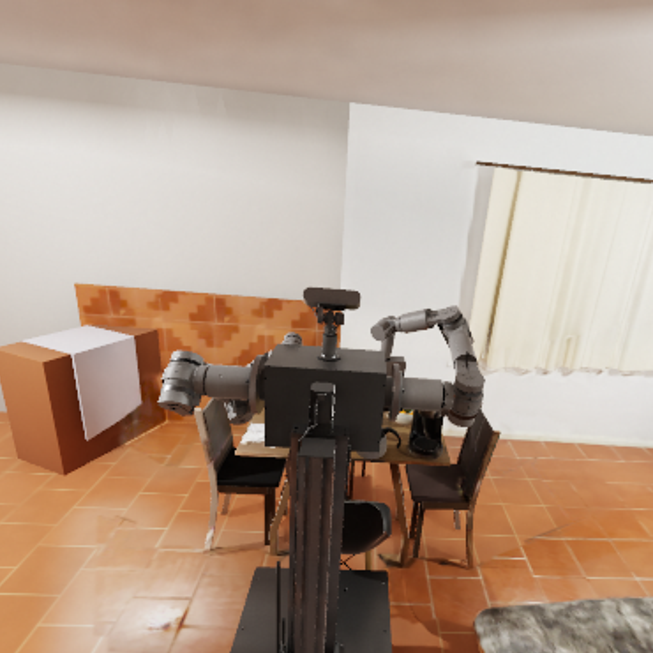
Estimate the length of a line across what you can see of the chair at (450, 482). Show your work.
Physical size ≈ 39.2 cm
Endpoints: (405, 473), (479, 488)
Apparent size = sqrt((479 - 405)^2 + (488 - 473)^2) = 76 px
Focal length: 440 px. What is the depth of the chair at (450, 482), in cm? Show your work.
Depth = focal length * physical size / apparent size = 440 * 39.2 / 76 = 226.9 cm
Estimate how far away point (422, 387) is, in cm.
122.9
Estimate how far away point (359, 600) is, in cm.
158.9
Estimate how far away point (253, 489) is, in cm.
213.9
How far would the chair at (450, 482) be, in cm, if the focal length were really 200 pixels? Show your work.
Depth = focal length * physical size / apparent size = 200 * 39.2 / 76 = 103.2 cm
